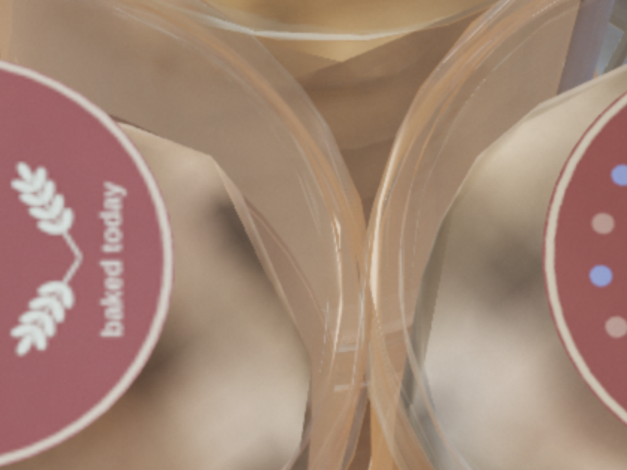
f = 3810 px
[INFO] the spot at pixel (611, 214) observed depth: 545 millimeters
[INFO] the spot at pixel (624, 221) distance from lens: 544 millimeters
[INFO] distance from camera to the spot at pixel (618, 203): 545 millimeters
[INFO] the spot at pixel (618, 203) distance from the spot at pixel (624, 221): 3 millimeters
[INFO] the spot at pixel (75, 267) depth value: 543 millimeters
